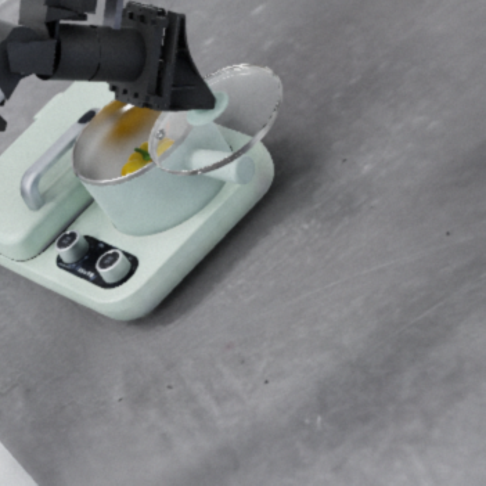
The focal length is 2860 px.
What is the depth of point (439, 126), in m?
3.089
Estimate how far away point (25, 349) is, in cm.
320.5
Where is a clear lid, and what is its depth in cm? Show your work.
Position in the image: (209, 148)
Endpoints: (159, 168), (275, 73)
Size in pixels = sqrt((275 - 159)^2 + (168 - 73)^2) = 150 px
Actual size ≈ 15.6 cm
Depth = focal length * actual size / size in pixels = 2860 * 15.6 / 150 = 297.4 cm
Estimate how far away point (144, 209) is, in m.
3.105
